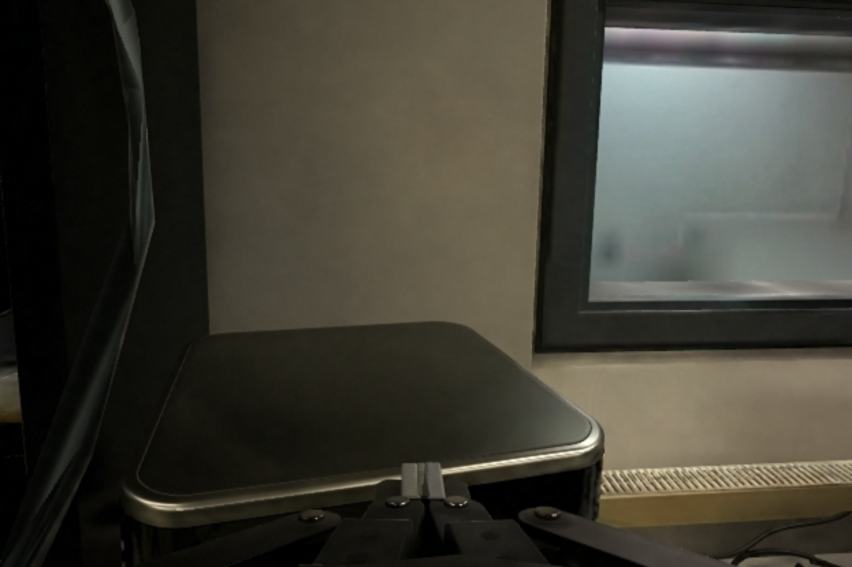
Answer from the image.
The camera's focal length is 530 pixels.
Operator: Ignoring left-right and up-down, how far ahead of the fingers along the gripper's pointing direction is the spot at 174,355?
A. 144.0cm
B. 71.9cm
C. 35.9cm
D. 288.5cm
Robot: C. 35.9cm
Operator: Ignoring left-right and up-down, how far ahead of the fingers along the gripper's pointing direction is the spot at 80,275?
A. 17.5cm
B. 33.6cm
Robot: A. 17.5cm
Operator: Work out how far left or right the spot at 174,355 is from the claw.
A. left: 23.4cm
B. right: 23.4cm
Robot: A. left: 23.4cm
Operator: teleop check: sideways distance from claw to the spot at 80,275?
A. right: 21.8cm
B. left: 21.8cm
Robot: B. left: 21.8cm
